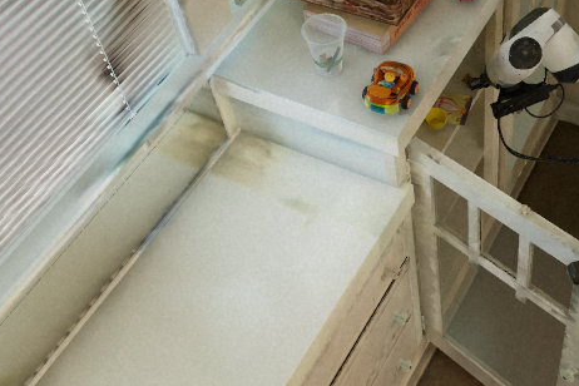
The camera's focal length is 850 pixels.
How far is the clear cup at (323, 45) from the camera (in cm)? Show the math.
True span ≈ 13.0 cm
Endpoints: (323, 14), (323, 76)
Span in the image = 76 - 14 = 62 px
Depth = focal length · true span / span in the image = 850 · 13.0 / 62 = 178.2 cm
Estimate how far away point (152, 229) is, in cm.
185.8
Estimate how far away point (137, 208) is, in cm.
178.6
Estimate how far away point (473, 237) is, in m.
1.845
